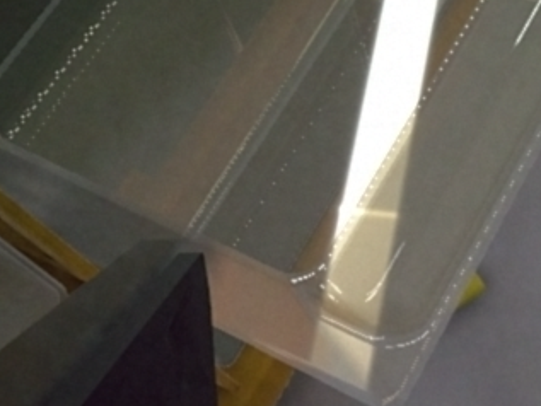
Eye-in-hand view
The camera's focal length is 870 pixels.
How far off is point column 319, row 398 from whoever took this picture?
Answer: 312 mm.
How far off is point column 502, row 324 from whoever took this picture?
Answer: 304 mm.
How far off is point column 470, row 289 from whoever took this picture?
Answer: 303 mm.
